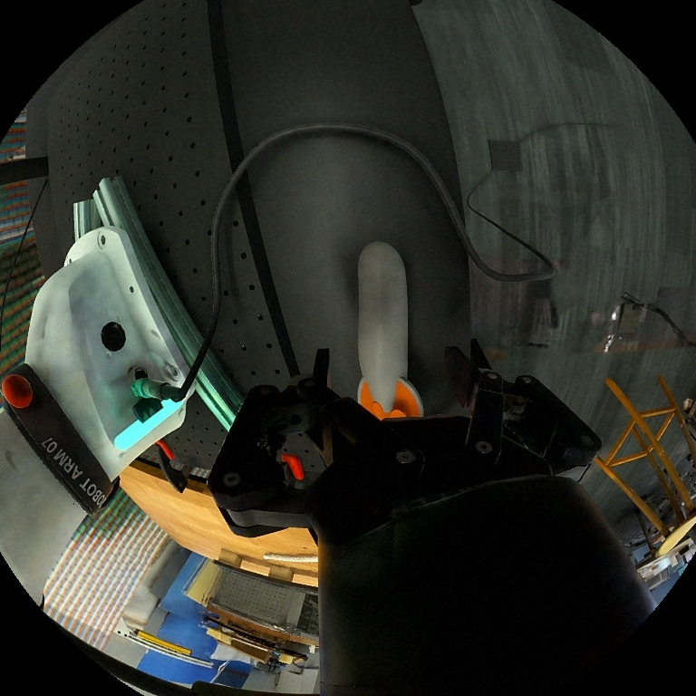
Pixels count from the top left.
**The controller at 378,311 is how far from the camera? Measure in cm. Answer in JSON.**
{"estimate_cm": 16.5}

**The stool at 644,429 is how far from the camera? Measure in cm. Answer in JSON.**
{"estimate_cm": 63.7}

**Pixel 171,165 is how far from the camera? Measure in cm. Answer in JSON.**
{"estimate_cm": 15.9}

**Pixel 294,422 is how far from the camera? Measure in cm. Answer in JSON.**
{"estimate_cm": 11.7}

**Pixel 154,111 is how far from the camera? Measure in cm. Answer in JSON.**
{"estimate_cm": 13.4}

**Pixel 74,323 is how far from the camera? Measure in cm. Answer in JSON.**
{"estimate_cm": 12.7}

